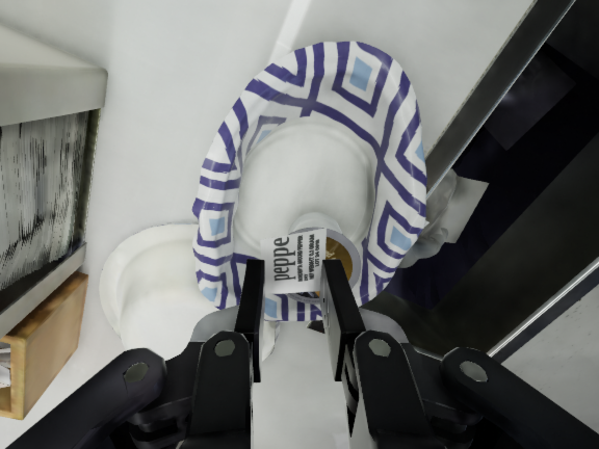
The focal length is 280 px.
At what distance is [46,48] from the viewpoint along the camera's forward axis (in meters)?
0.127

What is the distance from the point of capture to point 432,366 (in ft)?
0.234

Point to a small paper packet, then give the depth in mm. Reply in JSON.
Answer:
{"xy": [295, 268], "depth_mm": 107}

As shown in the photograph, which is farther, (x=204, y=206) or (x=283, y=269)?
(x=204, y=206)

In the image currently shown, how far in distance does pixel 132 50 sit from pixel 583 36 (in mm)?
285

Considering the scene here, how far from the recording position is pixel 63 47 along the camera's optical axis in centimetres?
13.9

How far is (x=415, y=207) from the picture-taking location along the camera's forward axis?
148 mm

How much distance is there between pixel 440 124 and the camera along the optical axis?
0.567 feet

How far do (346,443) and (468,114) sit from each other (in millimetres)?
359

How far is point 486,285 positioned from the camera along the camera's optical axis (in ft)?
0.976

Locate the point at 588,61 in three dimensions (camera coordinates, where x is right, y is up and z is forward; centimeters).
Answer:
(21.4, 12.2, 22.5)

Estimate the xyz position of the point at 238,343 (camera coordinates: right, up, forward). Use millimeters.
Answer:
(-15, -29, 67)

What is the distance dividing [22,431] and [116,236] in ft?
0.996

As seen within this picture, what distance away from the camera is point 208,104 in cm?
15.7

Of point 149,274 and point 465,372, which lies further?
point 149,274

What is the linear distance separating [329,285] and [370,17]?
0.457 feet

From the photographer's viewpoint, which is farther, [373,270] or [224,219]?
[373,270]

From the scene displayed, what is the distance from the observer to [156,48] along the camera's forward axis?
0.143 m
